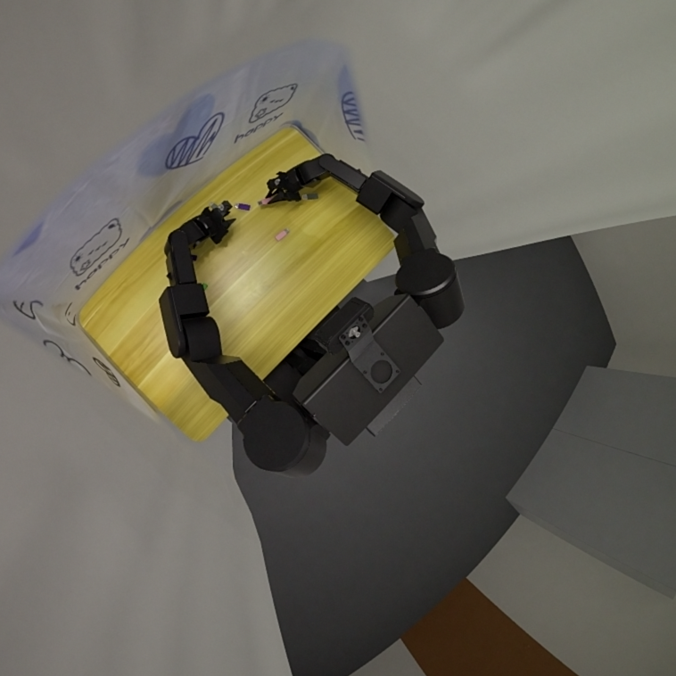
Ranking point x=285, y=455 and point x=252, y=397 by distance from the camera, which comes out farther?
That's point x=252, y=397.

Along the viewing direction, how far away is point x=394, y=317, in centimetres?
55.2 cm.

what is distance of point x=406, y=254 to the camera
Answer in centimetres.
The depth is 69.0 cm.

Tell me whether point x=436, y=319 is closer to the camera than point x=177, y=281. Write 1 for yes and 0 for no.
1

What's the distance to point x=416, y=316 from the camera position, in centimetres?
The depth is 56.5 cm.

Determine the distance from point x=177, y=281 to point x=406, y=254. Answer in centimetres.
Roughly 53.7 cm in a straight line.

